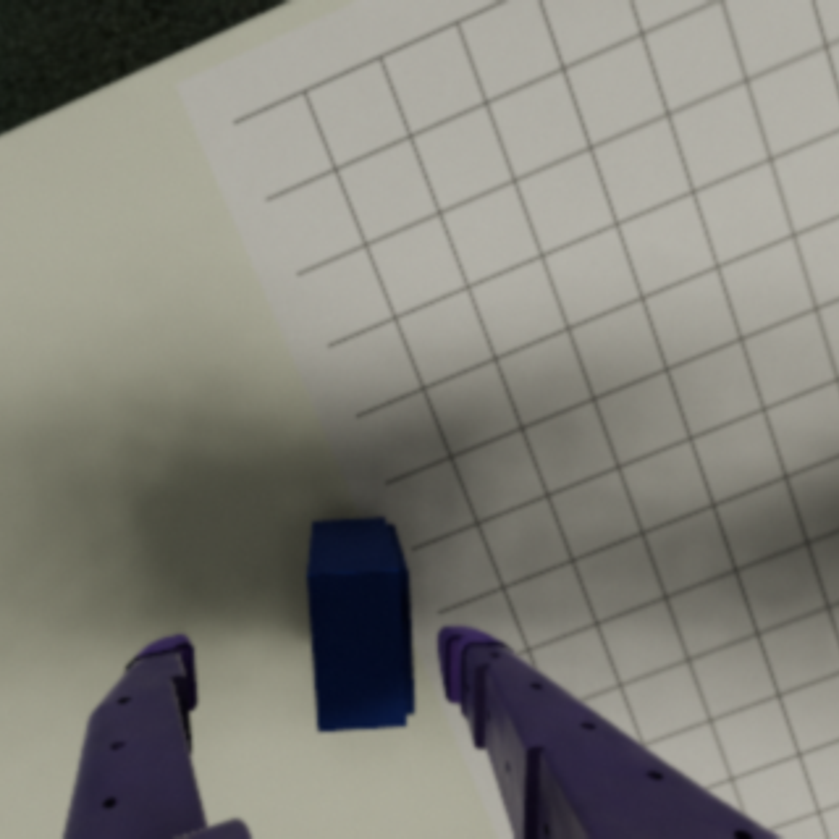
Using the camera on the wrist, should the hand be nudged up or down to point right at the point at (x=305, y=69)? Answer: Up.
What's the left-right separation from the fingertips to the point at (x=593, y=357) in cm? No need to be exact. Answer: 5 centimetres right.
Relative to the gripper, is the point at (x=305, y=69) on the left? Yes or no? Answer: Yes.
